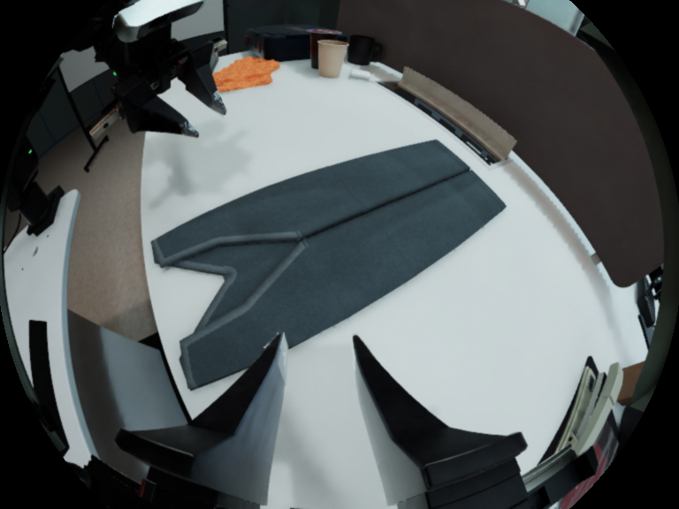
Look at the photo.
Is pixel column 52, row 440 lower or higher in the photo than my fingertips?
Lower

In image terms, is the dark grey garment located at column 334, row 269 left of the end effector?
No

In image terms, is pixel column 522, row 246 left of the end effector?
No

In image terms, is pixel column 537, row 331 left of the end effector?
No

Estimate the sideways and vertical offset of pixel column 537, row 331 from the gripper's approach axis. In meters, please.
0.26 meters to the right and 0.10 meters down

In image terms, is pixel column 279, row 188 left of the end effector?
Yes

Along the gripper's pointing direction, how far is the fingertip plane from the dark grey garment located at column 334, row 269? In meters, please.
0.10 meters

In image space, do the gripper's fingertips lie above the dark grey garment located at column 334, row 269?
No

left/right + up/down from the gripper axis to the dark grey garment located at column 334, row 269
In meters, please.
0.01 meters to the right and 0.02 meters down

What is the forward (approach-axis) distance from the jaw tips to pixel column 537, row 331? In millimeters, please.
56 millimeters

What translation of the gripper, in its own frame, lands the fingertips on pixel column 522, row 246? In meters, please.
0.29 meters to the right, 0.03 meters down and 0.16 meters forward

